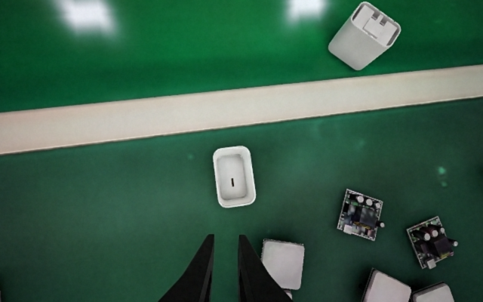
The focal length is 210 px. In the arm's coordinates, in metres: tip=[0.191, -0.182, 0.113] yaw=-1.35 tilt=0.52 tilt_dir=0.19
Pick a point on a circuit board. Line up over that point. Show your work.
Circuit board: at (358, 213)
Spot straight below the gripper: (224, 213)
Gap right in the picture ≈ 0.124 m
Gap up in the picture ≈ 0.006 m
Picture right, in the arm's axes = (cos(yaw), sin(yaw)) = (cos(-1.35), sin(-1.35)) = (0.219, -0.976)
Picture up, in the arm's axes = (-sin(yaw), cos(yaw)) = (0.976, 0.219)
Move = gap right * picture right + gap up * picture up = 0.124 * (0.219, -0.976) + 0.006 * (0.976, 0.219) = (0.033, -0.120) m
New position = tip + move = (0.191, -0.182) + (0.033, -0.120) = (0.224, -0.302) m
Length of the move = sqrt(0.033^2 + (-0.120)^2) = 0.124 m
Lined up before moving (within 0.02 m)? 0.124 >= 0.02, so no
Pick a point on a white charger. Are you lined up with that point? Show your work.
White charger: at (360, 40)
Spot straight below the gripper: (224, 213)
Gap right in the picture ≈ 0.119 m
Gap up in the picture ≈ 0.166 m
Picture right, in the arm's axes = (cos(yaw), sin(yaw)) = (cos(-1.35), sin(-1.35)) = (0.219, -0.976)
Picture up, in the arm's axes = (-sin(yaw), cos(yaw)) = (0.976, 0.219)
Move = gap right * picture right + gap up * picture up = 0.119 * (0.219, -0.976) + 0.166 * (0.976, 0.219) = (0.188, -0.080) m
New position = tip + move = (0.191, -0.182) + (0.188, -0.080) = (0.379, -0.262) m
Length of the move = sqrt(0.188^2 + (-0.080)^2) = 0.204 m
Lined up (within 0.02 m)? 0.204 >= 0.02, so no
